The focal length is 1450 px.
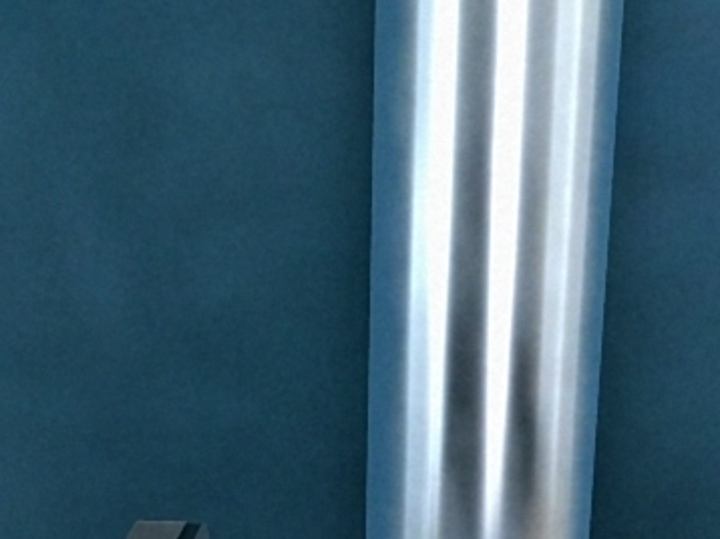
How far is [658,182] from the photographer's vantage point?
0.605 feet

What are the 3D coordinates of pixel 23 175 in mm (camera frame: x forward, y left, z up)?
(190, 43, 12)

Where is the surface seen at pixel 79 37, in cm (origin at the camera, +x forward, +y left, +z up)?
(18.6, 3.4, 2.9)

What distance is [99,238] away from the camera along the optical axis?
191 millimetres

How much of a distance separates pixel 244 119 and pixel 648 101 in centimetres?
5.1

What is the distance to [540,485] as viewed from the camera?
0.543 ft

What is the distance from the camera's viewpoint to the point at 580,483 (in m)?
0.170

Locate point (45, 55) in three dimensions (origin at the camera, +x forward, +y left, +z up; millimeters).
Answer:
(187, 39, 26)

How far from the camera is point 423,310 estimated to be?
0.532 ft

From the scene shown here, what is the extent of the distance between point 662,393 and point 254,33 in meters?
0.070

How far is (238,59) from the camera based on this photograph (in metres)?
0.185

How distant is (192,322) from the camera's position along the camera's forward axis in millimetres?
193

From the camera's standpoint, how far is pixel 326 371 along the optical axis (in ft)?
0.634

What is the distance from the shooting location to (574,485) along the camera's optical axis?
16.9 cm

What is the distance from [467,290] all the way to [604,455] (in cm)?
4.6
